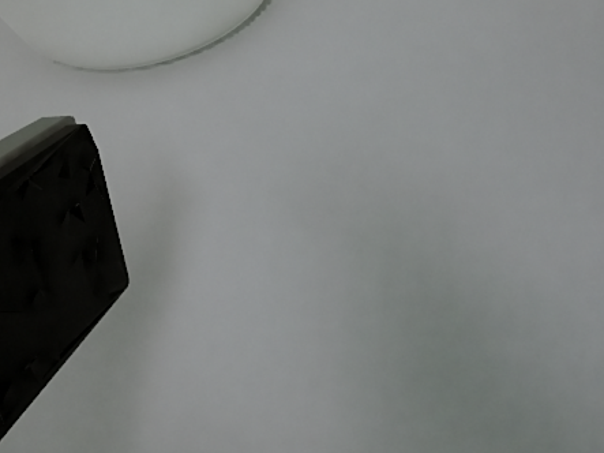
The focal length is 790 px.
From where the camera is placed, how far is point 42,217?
9.1 centimetres

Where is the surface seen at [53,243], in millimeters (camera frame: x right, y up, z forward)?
(-26, -2, 93)

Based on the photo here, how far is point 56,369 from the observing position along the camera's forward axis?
0.093 m

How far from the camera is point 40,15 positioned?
0.522 feet

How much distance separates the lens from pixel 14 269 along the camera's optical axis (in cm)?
8.6

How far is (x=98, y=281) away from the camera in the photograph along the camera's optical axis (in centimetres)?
10.2

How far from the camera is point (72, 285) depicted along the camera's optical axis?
0.096 metres

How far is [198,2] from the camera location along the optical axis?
6.28 inches

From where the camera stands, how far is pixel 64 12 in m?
0.156

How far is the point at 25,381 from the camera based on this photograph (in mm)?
87
